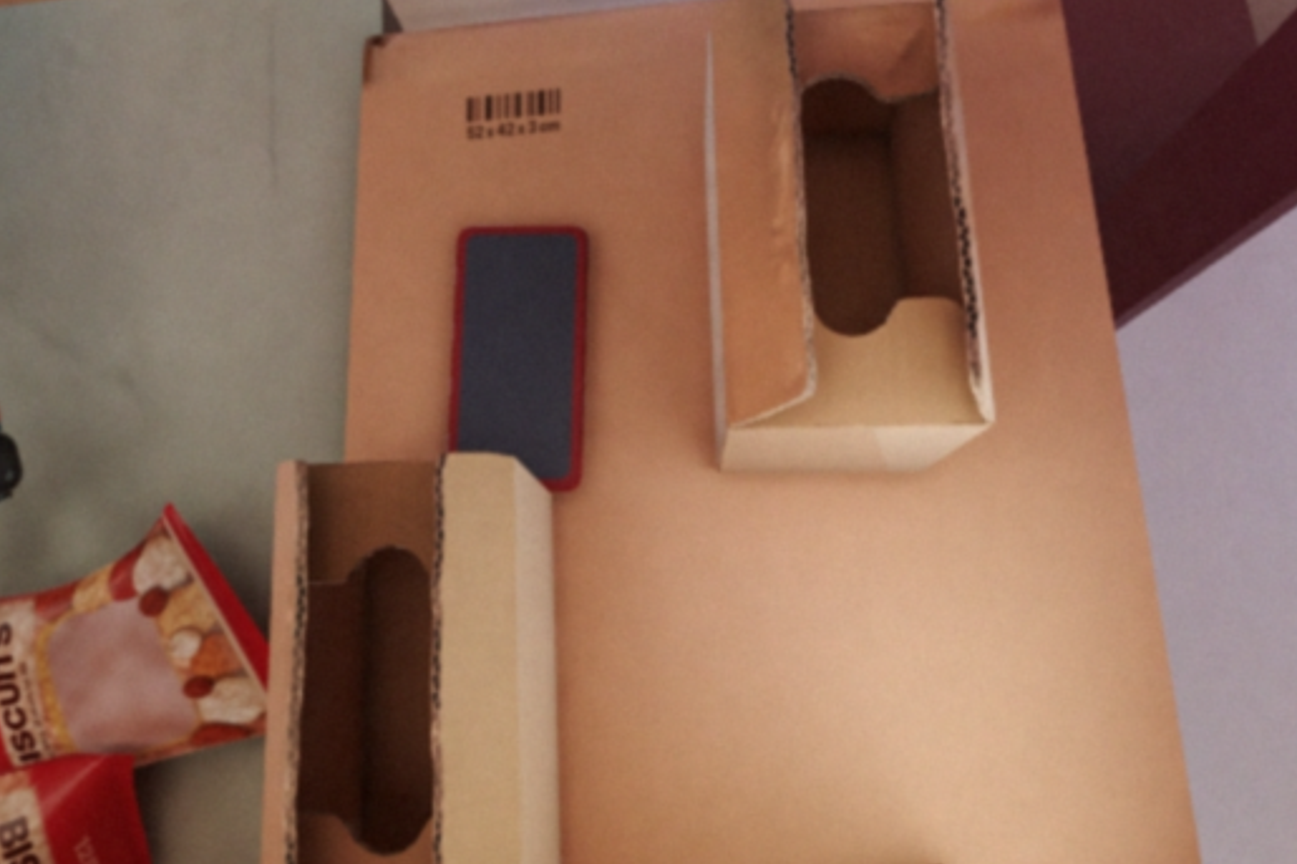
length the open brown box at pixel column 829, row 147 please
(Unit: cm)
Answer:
22.7 centimeters
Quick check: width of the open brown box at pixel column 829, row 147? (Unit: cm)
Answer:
12.0 centimeters
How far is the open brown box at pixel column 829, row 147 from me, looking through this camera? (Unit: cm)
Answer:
63.4 centimeters
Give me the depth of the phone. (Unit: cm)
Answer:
63.2 centimeters
